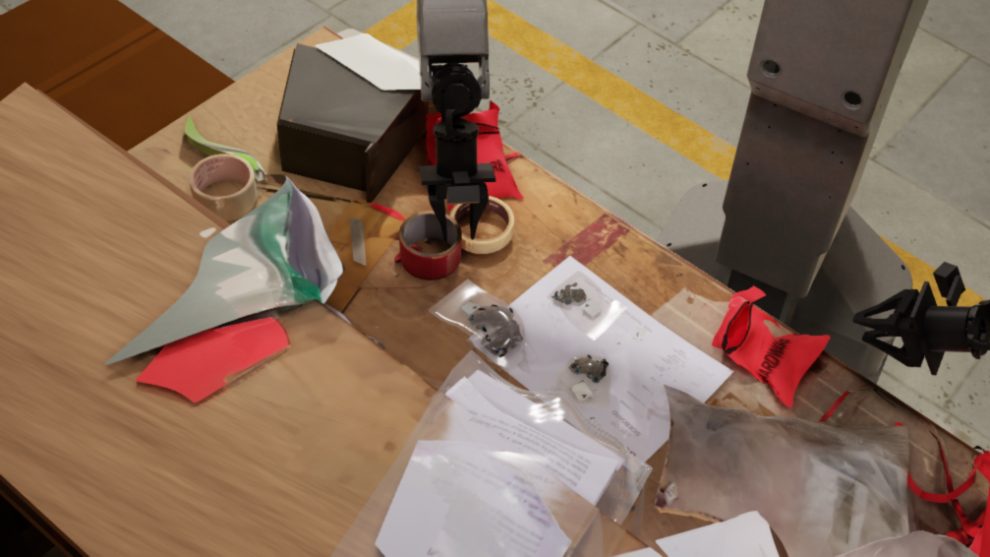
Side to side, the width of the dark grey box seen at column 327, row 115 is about 0.7 feet.
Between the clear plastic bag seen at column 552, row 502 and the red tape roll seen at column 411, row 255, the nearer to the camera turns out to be the clear plastic bag.
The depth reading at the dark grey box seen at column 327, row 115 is 6.3 feet.
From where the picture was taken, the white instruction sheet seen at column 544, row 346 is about 6.0 feet away.
